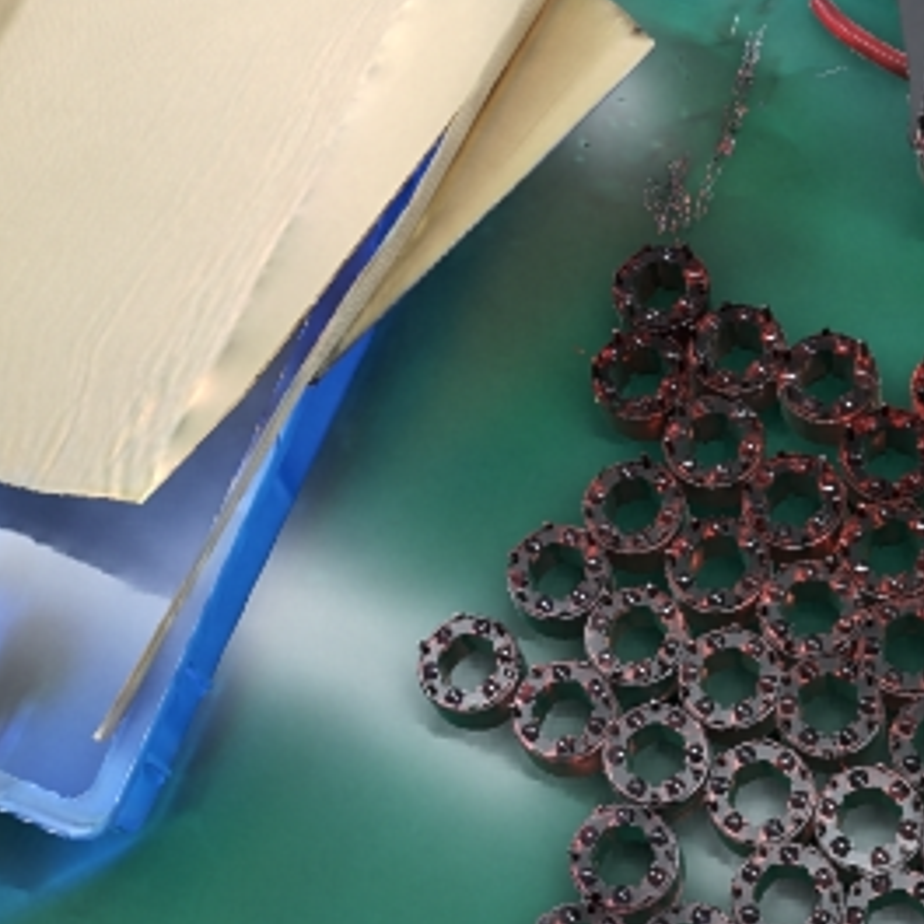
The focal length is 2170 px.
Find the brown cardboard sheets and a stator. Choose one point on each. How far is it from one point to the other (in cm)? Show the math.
Brown cardboard sheets: pixel (40, 239), depth: about 113.7 cm
Stator: pixel (908, 523), depth: about 100.5 cm
Offset across the image: about 45.6 cm
Depth offset = 113.7 - 100.5 = 13.2 cm
Total distance = sqrt(offset across the image^2 + depth offset^2) = sqrt(45.6^2 + 13.2^2) = 47.5 cm
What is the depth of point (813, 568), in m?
1.00
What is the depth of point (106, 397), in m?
1.07
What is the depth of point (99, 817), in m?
0.96
